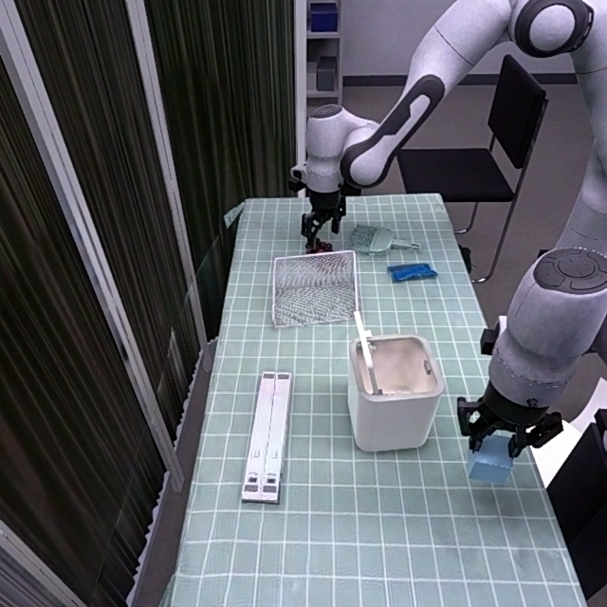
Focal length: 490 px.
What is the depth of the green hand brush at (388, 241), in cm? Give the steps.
Real size ≈ 19.3 cm
Edges: (349, 238), (421, 244)
Size in pixels = sqrt((421 - 349)^2 + (244 - 238)^2) = 72 px
Depth = focal length * real size / size in pixels = 490 * 19.3 / 72 = 131.3 cm
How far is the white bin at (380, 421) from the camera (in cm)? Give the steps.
Real size ≈ 20.8 cm
Edges: (396, 333), (396, 449)
Size in pixels = 449 - 333 = 116 px
Depth = focal length * real size / size in pixels = 490 * 20.8 / 116 = 87.9 cm
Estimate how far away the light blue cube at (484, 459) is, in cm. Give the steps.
Real size ≈ 6.5 cm
Edges: (467, 459), (511, 459)
Size in pixels = 511 - 467 = 44 px
Depth = focal length * real size / size in pixels = 490 * 6.5 / 44 = 72.4 cm
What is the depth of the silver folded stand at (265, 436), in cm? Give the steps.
Real size ≈ 6.5 cm
Edges: (251, 435), (286, 439)
Size in pixels = sqrt((286 - 251)^2 + (439 - 435)^2) = 35 px
Depth = focal length * real size / size in pixels = 490 * 6.5 / 35 = 91.0 cm
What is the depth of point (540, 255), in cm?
128.2
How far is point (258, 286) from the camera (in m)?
1.230
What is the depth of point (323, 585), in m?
0.731
